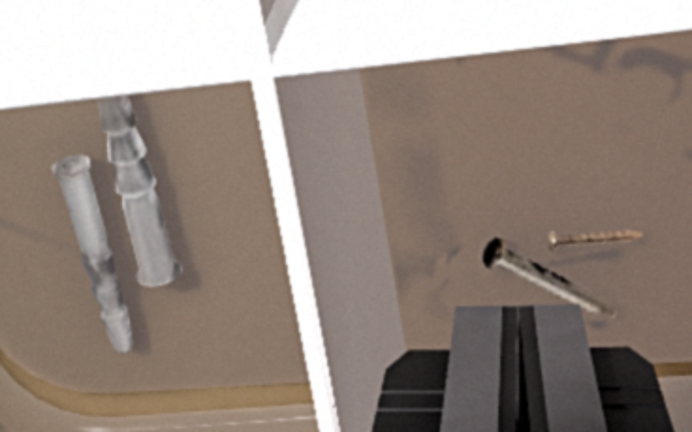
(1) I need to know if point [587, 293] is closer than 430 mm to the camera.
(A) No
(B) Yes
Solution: B
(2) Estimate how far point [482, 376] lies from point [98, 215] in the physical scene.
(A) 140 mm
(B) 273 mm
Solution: A
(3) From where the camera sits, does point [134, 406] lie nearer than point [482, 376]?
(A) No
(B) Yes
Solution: A
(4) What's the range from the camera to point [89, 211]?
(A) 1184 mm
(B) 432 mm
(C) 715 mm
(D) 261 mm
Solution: D
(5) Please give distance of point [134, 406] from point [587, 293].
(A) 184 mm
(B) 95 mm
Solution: B
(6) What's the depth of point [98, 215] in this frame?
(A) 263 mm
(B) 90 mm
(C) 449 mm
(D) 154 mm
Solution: A
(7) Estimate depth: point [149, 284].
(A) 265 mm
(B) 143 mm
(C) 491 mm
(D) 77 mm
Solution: A
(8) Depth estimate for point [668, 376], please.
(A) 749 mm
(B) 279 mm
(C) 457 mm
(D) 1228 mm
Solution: B
